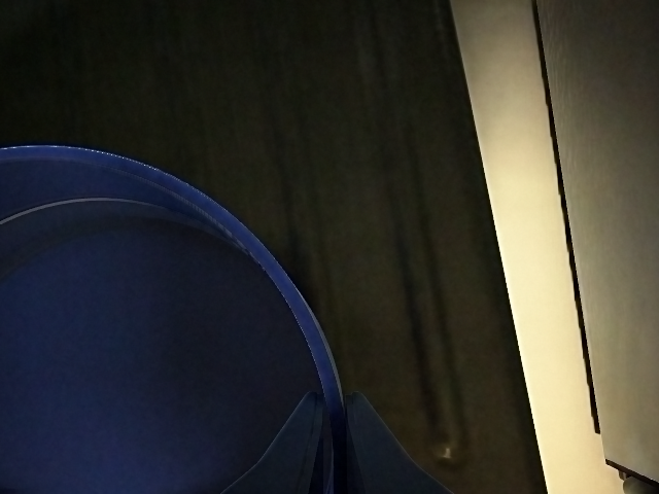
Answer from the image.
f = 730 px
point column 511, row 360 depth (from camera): 7.6 inches
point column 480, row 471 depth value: 7.5 inches
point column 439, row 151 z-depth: 8.0 inches
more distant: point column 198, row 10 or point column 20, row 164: Point column 198, row 10
